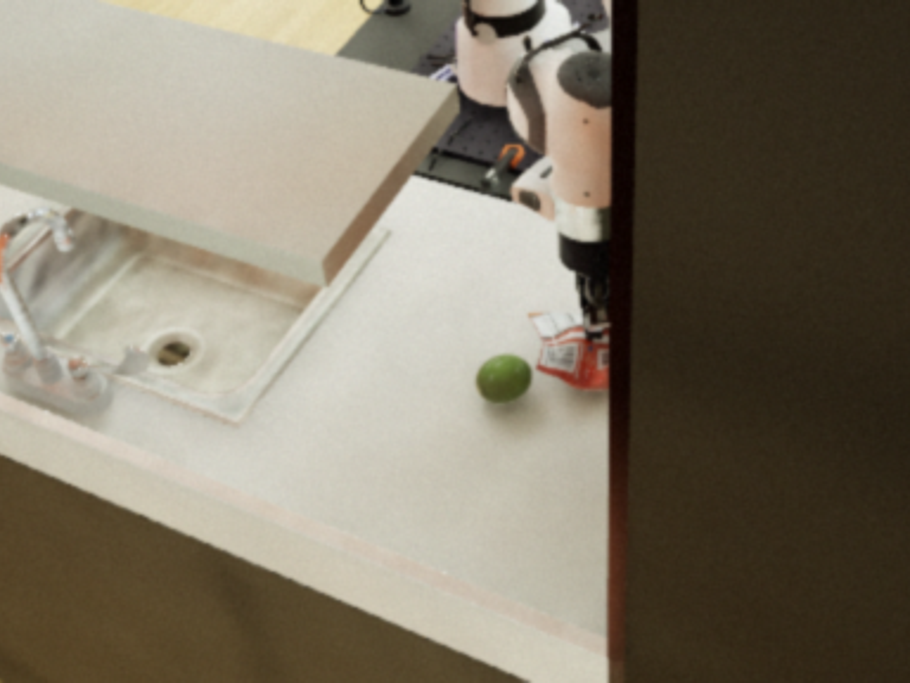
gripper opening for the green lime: 0.2 feet
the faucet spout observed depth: 4.4 feet
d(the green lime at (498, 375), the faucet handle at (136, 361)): 1.3 feet
